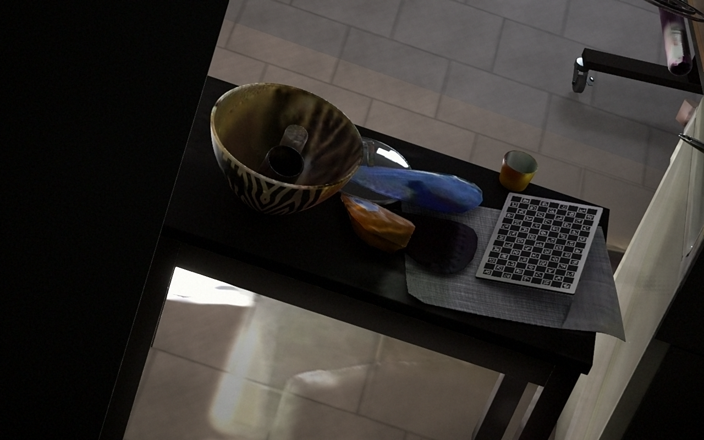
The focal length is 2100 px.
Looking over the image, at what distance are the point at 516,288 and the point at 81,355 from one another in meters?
0.89

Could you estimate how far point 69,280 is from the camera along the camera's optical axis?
162.75 inches

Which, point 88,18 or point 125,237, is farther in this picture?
point 125,237

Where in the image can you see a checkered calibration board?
(522,231)

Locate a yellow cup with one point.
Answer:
(510,174)

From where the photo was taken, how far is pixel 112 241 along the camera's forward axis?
159.64 inches

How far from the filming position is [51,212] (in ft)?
13.23

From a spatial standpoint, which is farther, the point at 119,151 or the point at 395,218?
the point at 395,218

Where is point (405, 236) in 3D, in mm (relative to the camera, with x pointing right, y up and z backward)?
(104, -32, -4124)

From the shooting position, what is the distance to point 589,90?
610.7 cm

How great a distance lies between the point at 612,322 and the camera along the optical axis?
4.18 m

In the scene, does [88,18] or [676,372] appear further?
[676,372]

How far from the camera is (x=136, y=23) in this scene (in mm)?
3730

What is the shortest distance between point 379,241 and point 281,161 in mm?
250

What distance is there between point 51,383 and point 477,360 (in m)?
0.89

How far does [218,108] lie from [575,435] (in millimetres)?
1197

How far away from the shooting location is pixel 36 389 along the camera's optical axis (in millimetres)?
4337

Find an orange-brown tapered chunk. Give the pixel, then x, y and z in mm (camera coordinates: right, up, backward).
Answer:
(396,234), at (87, -28, -4122)

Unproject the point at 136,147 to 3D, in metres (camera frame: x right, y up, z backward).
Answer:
(-0.402, 0.136, -3.902)

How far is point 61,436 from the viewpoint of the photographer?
4412mm
